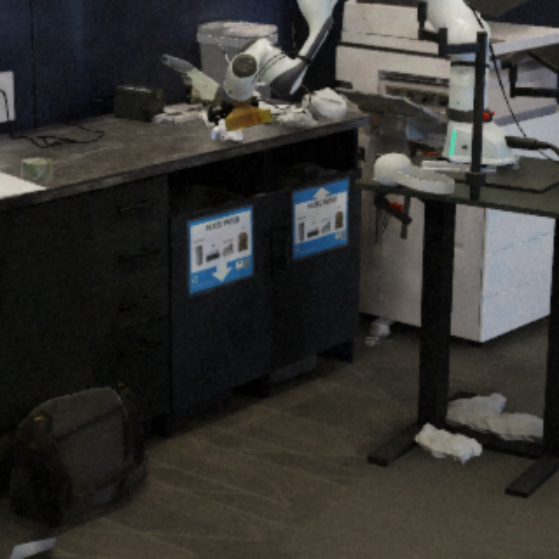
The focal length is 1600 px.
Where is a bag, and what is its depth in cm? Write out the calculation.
Pixel: (49, 448)
Endpoints: (10, 474), (142, 441)
Size in the image = sqrt((142 - 10)**2 + (474 - 441)**2) = 136 px
Real size ~ 38.3 cm
Distance = focal length * real size / size in the image = 1600 * 38.3 / 136 = 450.6 cm
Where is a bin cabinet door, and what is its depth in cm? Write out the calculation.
Pixel: (234, 282)
Endpoints: (220, 204), (220, 393)
Size in the image = 393 - 204 = 189 px
Real size ~ 59.5 cm
Distance = focal length * real size / size in the image = 1600 * 59.5 / 189 = 503.7 cm
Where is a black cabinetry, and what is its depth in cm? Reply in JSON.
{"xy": [116, 255], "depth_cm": 447.1}
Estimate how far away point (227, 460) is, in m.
4.652
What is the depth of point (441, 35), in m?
4.089
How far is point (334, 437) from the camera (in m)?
4.821
